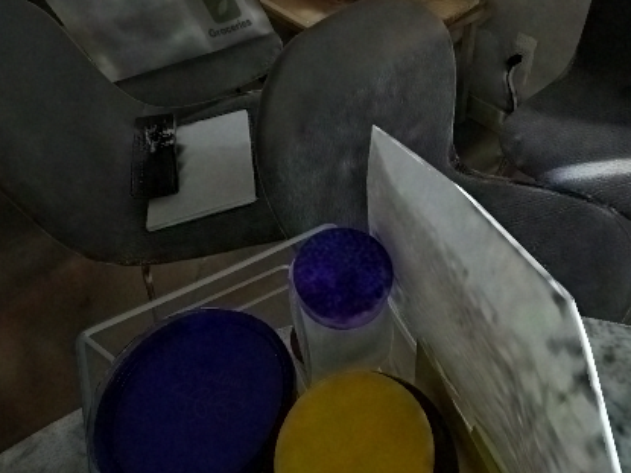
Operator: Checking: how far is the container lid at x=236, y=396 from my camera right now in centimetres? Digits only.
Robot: 21.2
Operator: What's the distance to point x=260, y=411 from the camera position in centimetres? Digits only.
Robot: 20.5
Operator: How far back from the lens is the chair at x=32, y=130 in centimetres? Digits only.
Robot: 79.9
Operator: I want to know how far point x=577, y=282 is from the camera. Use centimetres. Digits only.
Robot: 66.5
